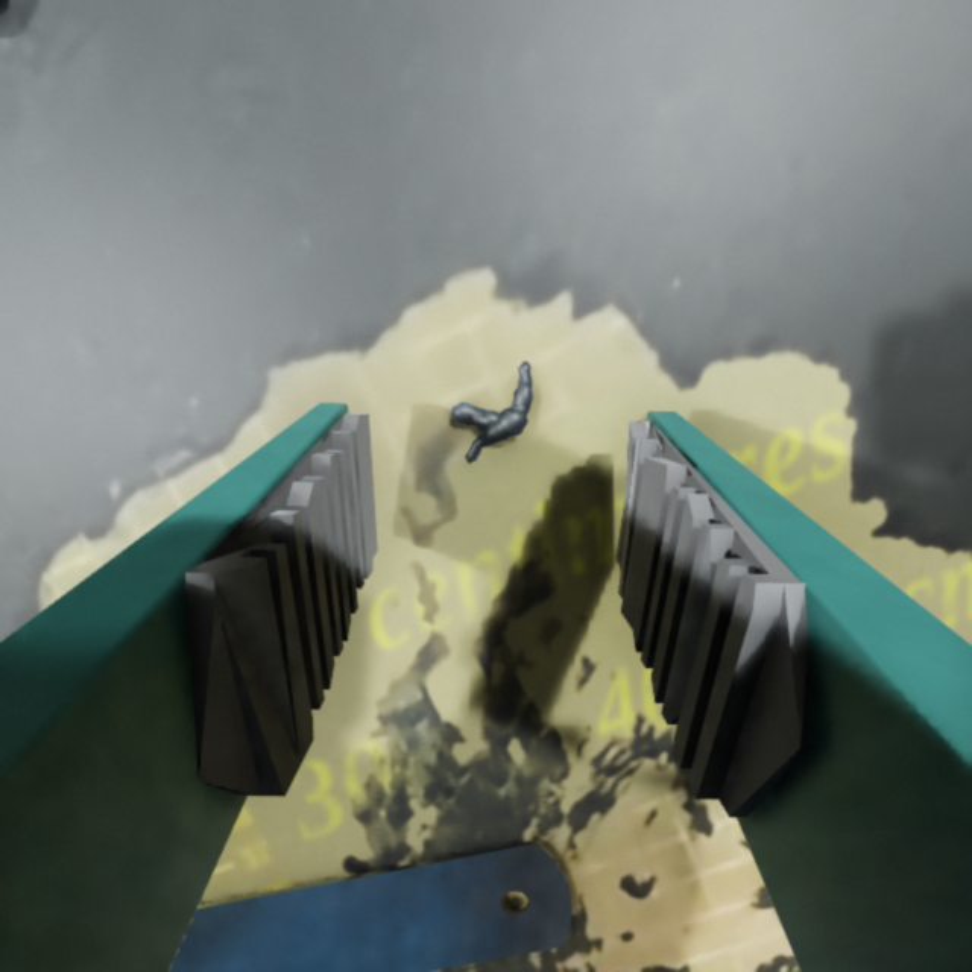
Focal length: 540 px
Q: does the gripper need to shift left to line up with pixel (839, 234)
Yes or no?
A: No
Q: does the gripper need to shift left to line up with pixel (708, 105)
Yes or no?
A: No
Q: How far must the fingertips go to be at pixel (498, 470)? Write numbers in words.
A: Fourteen millimetres
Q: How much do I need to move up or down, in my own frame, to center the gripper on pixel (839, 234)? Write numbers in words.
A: Up thirty-five millimetres
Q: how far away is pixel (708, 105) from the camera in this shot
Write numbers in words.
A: Eighty-four millimetres
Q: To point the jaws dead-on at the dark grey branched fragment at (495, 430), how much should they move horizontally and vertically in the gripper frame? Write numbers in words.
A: Right zero millimetres; up five millimetres
